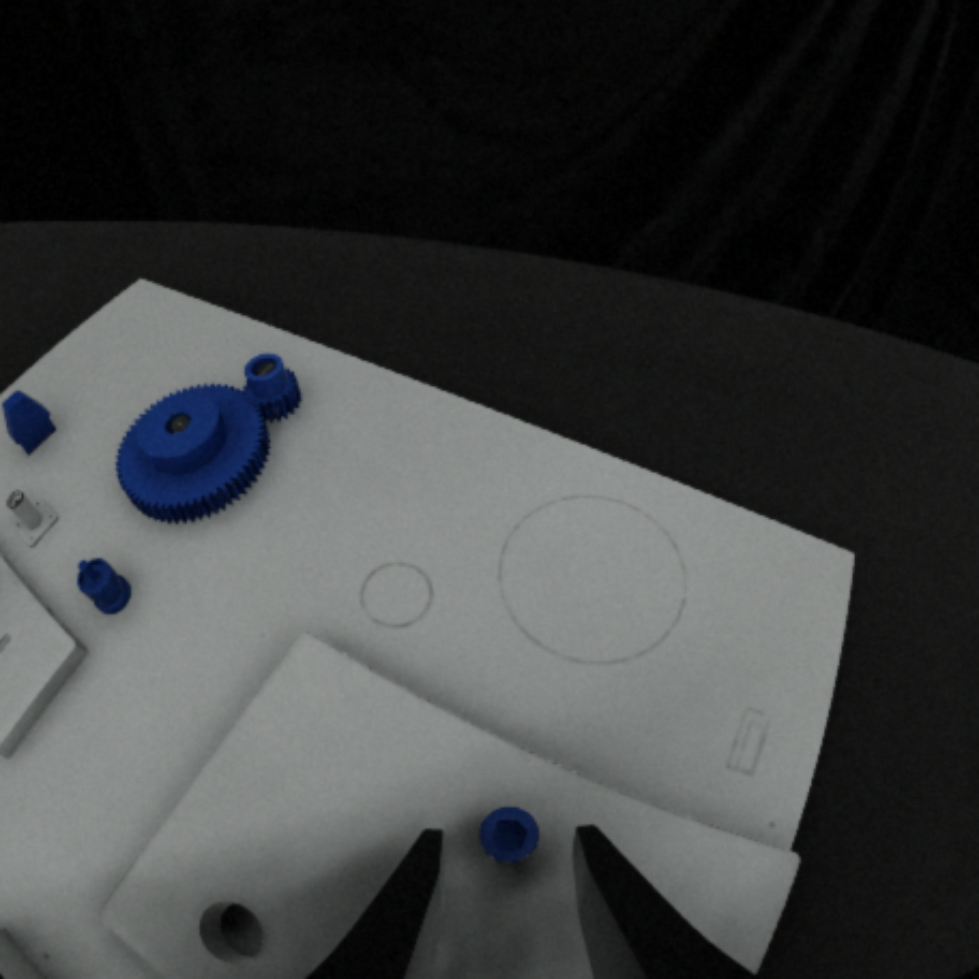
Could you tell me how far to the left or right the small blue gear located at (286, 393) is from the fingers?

3.2 inches to the left

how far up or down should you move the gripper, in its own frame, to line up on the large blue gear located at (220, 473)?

2.3 inches up

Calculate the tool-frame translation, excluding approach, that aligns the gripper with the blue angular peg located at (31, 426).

8.0 inches to the left; 3.0 inches up

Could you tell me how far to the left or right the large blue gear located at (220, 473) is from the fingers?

3.9 inches to the left

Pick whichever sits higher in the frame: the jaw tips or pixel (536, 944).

the jaw tips

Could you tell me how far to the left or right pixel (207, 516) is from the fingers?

4.1 inches to the left

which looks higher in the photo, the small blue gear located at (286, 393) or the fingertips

the small blue gear located at (286, 393)

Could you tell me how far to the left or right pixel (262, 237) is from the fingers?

5.6 inches to the left

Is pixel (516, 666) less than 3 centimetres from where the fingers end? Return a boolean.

false

